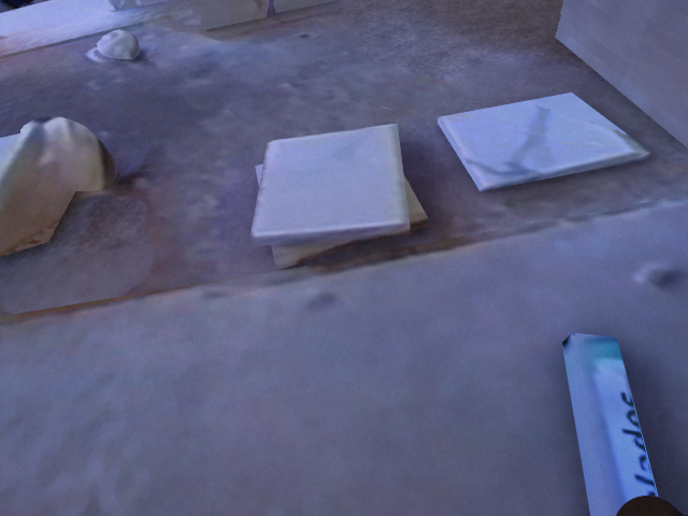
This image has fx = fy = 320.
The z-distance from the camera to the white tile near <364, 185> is 21.8 cm.
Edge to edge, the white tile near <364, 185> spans 10.2 cm.
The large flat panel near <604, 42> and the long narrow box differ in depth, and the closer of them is the long narrow box.
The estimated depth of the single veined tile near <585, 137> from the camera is 22.7 cm.
